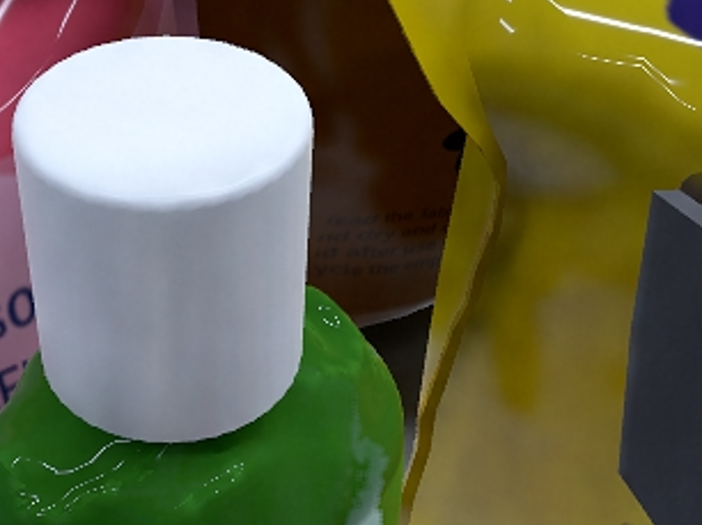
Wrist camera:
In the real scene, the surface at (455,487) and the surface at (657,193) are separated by 0.169 meters, point to point.
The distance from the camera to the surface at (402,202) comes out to 0.301 meters.
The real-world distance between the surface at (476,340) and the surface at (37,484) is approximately 0.110 meters.
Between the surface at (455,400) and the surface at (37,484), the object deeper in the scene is the surface at (455,400).
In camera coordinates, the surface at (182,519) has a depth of 0.125 meters.
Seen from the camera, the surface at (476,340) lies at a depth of 0.215 meters.
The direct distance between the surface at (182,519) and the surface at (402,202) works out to 0.185 meters.
